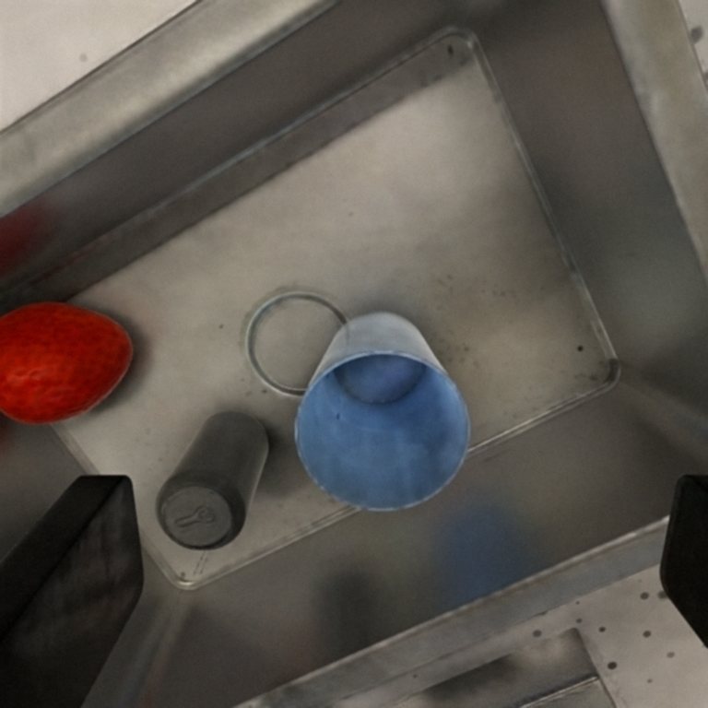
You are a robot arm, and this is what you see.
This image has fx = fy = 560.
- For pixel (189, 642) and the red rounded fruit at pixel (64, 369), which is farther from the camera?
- pixel (189, 642)
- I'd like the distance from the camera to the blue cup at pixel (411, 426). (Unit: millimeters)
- 195 mm
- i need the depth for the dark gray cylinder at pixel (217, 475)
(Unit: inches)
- 6.8 in
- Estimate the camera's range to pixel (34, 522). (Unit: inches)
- 7.8 in
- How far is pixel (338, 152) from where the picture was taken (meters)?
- 0.194 m
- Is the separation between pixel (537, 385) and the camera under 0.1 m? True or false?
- false
